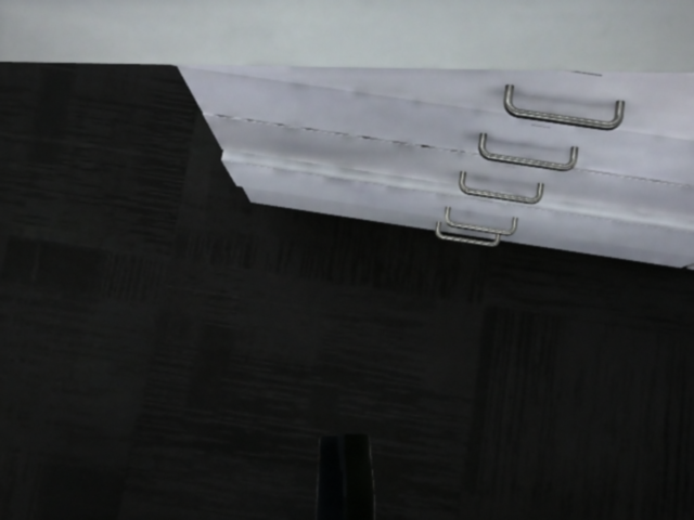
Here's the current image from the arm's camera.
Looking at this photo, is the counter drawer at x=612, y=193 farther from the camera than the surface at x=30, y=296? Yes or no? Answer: no
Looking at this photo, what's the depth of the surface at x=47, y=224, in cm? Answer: about 141.4 centimetres
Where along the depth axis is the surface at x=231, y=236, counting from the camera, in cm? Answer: about 140.7 centimetres
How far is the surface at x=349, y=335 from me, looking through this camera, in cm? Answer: about 136.9 centimetres
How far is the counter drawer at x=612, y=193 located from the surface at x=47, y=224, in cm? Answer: about 103.3 centimetres
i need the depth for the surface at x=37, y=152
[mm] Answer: about 1443 millimetres
